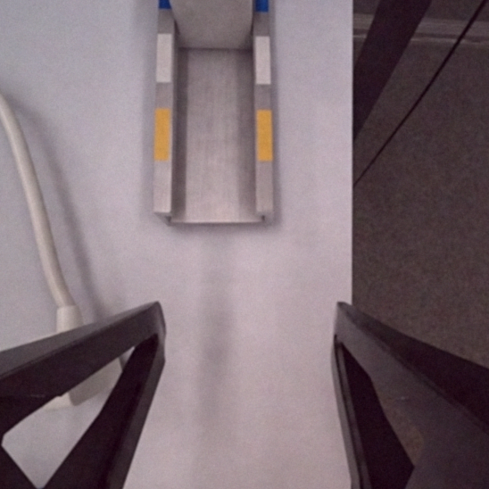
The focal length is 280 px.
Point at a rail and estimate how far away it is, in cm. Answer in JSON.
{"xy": [216, 86], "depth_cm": 17.5}
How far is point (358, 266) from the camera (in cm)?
79.6
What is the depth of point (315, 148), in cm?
18.3
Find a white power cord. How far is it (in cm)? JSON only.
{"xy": [49, 260], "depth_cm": 14.3}
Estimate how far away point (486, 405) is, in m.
0.036
